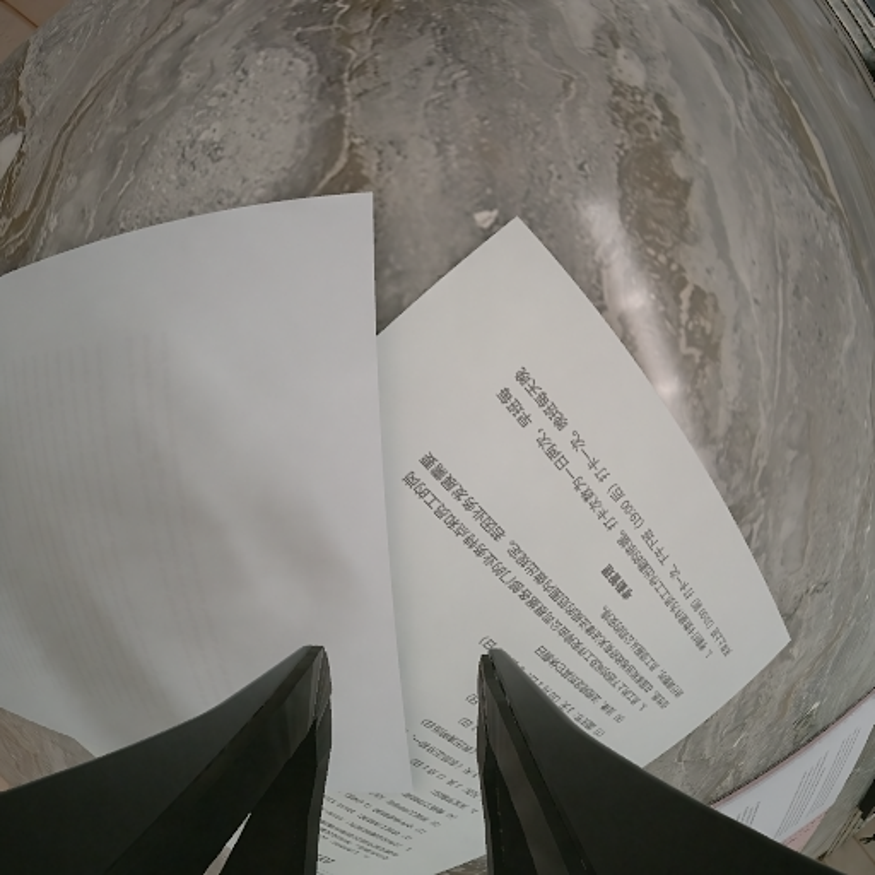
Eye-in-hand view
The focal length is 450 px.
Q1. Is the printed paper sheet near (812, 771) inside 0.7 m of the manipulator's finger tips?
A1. yes

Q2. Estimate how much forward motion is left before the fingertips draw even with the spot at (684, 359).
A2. 0.057 m more.

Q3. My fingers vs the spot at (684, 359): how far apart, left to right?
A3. Should be 0.081 m to the right.

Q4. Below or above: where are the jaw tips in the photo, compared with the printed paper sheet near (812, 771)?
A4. The jaw tips appear above the printed paper sheet near (812, 771) in the photo.

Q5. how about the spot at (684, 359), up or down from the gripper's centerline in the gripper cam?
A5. Needs to go up.

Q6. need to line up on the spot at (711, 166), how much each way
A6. Just 0.096 m to the right and 0.126 m up.

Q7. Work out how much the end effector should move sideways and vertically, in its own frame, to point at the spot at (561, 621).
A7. To line the gripper up with the spot at (561, 621) in its own frame, it should move 0.045 m to the right and 0.024 m down.

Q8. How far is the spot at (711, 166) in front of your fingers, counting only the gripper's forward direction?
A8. It's 0.061 m.

